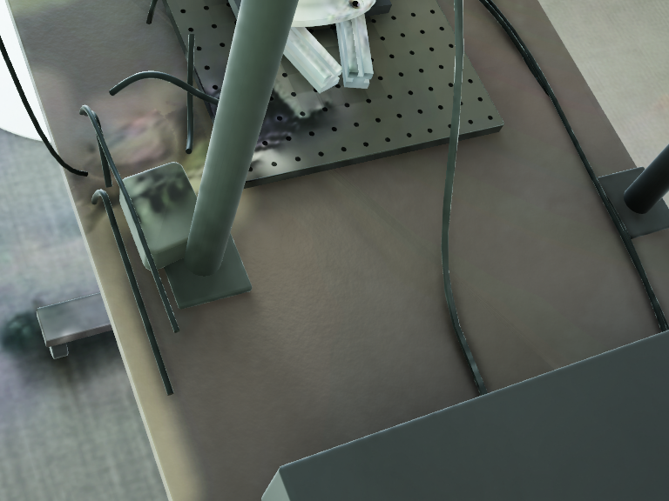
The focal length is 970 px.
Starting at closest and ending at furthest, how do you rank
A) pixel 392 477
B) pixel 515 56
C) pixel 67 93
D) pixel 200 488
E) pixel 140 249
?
pixel 392 477 < pixel 200 488 < pixel 140 249 < pixel 67 93 < pixel 515 56

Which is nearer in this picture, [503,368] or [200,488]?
[200,488]

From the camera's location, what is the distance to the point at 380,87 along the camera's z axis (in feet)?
3.40

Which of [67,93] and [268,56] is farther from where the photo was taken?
[67,93]

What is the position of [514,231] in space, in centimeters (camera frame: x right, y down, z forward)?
(18.6, -1.9, 100.2)

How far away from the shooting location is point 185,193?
0.89m

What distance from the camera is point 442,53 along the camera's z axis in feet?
3.55

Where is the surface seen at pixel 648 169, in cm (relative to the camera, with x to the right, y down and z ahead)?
(32.9, -8.5, 100.9)

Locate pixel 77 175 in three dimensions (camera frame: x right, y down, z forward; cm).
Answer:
(-23.9, -7.0, 91.9)

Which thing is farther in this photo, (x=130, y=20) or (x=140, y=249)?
(x=130, y=20)

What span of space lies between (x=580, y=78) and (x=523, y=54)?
0.246 ft

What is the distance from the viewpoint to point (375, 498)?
73.9 cm

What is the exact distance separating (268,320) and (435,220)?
211mm

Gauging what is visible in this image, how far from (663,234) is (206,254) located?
20.00 inches

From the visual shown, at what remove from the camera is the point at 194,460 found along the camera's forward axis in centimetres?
81.3

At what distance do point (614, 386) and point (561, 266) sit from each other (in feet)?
0.62

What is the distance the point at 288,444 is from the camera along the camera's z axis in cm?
83.8

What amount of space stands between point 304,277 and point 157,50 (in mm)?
292

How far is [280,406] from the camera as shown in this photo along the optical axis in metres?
0.85

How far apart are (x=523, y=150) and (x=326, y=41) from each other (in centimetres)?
24.5

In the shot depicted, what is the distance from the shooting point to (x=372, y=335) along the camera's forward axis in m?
0.91

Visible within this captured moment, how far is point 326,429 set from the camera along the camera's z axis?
2.796 feet

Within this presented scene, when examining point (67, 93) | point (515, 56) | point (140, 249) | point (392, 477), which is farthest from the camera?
point (515, 56)
